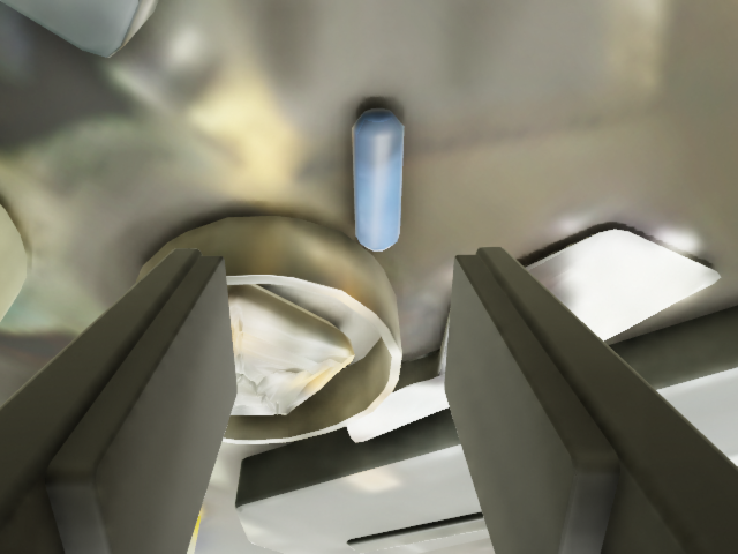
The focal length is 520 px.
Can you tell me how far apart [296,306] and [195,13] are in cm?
8.5

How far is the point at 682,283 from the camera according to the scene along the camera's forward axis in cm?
16.3

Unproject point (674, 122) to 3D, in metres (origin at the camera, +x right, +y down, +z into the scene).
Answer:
(0.076, -0.038, 0.131)

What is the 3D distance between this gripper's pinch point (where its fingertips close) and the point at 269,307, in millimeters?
76

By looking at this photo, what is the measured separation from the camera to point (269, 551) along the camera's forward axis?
311mm

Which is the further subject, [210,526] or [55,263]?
[210,526]

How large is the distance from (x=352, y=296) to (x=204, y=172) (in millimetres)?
50

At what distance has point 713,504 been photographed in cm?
3.0

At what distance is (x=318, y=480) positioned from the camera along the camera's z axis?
20.9 cm

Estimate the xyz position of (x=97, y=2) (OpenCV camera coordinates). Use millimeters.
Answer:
(-46, -46, 88)

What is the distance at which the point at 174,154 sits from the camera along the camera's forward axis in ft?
0.43

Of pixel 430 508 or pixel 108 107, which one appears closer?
pixel 108 107

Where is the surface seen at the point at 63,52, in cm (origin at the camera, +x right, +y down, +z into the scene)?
(-6.7, -4.9, 11.3)

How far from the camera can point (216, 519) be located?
0.915ft

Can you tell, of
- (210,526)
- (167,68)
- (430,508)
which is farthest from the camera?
(210,526)

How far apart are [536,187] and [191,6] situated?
0.311 ft

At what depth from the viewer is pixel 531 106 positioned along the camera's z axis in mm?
126

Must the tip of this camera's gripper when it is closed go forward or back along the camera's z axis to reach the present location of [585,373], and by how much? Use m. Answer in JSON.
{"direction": "back", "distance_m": 0.033}

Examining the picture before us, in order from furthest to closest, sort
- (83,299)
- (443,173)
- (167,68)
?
(83,299), (443,173), (167,68)

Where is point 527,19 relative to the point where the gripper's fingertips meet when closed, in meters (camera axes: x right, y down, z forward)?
(0.038, -0.063, 0.037)

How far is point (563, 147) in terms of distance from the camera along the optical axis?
5.28 inches

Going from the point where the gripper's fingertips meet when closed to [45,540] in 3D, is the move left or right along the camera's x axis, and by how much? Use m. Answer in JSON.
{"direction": "left", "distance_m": 0.017}

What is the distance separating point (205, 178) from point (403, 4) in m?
0.07

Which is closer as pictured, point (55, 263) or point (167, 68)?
point (167, 68)

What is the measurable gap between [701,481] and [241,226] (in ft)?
0.41

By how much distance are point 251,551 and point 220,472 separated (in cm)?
9.8

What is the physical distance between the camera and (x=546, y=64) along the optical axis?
0.12 meters
